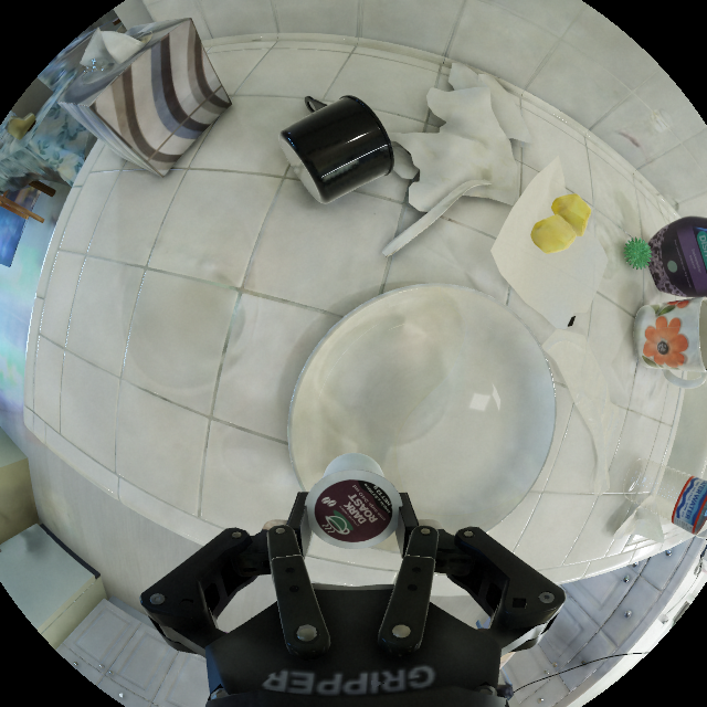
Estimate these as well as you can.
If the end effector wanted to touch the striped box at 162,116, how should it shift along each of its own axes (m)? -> left: 0.174 m, then up: 0.304 m, then forward: 0.016 m
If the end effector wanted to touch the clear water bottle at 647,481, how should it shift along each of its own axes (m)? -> right: 0.362 m, then down: 0.070 m, then forward: 0.042 m
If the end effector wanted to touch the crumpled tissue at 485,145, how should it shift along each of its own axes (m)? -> right: 0.127 m, then up: 0.286 m, then forward: 0.064 m
